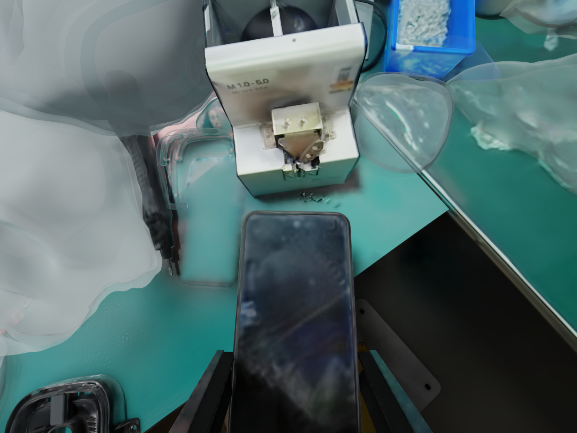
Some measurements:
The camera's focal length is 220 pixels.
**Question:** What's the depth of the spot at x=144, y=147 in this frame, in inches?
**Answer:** about 11.4 inches

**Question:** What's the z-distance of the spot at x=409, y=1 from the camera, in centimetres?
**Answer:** about 33.0 centimetres

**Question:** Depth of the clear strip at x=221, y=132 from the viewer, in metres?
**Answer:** about 0.298 metres

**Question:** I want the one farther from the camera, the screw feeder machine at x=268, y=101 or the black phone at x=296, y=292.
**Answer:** the screw feeder machine

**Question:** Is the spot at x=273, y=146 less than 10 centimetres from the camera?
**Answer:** nope

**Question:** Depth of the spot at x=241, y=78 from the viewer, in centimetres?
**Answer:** about 17.7 centimetres

